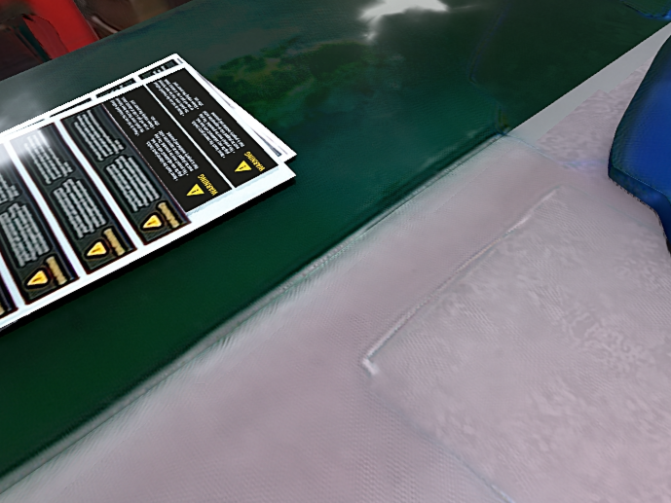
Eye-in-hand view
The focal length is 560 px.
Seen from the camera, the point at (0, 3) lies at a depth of 128 cm.
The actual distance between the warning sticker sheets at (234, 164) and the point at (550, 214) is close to 16 cm.
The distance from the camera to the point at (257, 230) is 28 cm.
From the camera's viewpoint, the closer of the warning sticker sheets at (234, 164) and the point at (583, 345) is the point at (583, 345).
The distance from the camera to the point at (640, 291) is 21 cm.
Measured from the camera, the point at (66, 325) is 26 cm away.
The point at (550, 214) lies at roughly 24 cm from the camera.
